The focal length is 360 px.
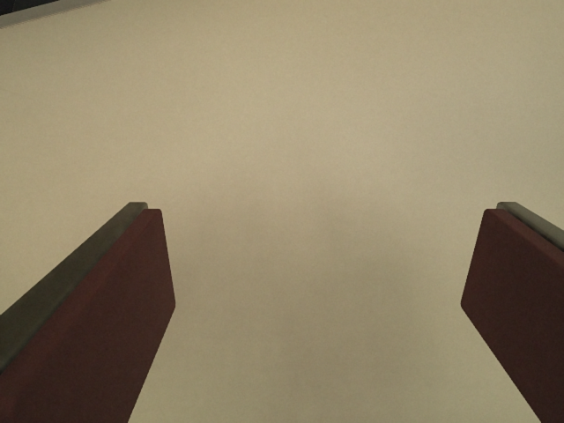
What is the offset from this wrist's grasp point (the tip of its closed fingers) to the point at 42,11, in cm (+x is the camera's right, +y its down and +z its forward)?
(-16.2, -13.9, 15.8)

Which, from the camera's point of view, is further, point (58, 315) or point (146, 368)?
point (146, 368)

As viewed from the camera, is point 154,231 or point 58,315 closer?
point 58,315

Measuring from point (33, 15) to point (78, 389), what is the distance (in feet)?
0.903

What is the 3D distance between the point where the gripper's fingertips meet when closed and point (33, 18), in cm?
26.5

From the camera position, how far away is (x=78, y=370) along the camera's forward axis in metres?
0.040

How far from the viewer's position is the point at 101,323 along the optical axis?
0.045m

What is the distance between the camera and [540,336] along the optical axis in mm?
53

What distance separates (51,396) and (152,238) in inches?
1.21

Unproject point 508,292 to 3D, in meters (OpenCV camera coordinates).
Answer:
(0.038, 0.014, 0.060)

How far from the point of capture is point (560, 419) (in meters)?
0.049

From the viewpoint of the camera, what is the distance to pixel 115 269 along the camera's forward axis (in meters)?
0.049

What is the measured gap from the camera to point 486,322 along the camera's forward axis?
6.7 cm

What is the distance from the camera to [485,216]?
6.7 centimetres

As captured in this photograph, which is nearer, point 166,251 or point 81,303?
point 81,303

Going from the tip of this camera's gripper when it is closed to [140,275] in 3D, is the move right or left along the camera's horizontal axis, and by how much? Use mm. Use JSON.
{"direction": "left", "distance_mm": 31}

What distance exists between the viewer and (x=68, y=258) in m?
0.049

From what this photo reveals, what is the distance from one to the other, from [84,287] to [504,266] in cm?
6.5

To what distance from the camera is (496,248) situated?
0.209 ft

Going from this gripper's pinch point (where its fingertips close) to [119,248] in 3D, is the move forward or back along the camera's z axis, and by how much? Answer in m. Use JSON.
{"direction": "back", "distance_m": 0.019}

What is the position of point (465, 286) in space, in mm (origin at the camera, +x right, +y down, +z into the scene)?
(38, 16, 74)

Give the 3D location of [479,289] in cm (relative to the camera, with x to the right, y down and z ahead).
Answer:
(3.8, 1.5, 6.9)
